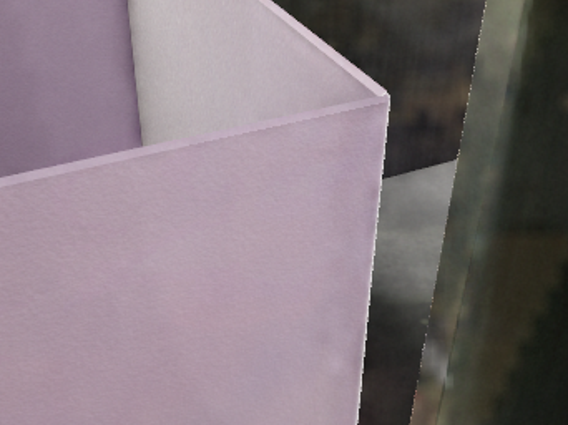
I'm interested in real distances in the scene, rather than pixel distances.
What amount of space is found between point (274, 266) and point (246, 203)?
33 mm

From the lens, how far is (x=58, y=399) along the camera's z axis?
26.1 centimetres

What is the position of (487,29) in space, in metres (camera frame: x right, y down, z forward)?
(0.060, -0.054, 0.219)

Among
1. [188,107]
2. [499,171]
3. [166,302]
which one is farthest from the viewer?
[188,107]

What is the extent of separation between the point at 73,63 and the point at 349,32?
220 mm

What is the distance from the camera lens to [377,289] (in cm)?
59.9

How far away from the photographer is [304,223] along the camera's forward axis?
0.267 metres

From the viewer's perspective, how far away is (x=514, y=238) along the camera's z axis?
26.1 centimetres

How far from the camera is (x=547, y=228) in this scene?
10.49 inches

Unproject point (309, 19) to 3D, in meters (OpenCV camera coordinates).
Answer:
(0.020, -0.153, 0.592)

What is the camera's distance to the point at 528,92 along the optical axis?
0.223 meters

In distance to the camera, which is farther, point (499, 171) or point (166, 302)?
point (166, 302)

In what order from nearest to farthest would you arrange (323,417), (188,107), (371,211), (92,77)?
(371,211) < (323,417) < (188,107) < (92,77)

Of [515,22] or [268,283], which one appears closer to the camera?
[515,22]

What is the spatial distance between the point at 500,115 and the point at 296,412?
0.165 m

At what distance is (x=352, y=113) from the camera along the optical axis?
0.249 m

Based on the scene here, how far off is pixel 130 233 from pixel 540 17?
0.138 meters

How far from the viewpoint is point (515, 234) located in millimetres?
260

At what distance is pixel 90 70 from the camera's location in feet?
1.815

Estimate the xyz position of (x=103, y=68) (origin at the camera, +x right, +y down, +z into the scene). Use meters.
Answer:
(-0.132, -0.105, 0.557)

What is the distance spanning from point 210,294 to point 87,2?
33.1cm

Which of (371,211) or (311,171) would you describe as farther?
(371,211)

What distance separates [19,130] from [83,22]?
0.093m
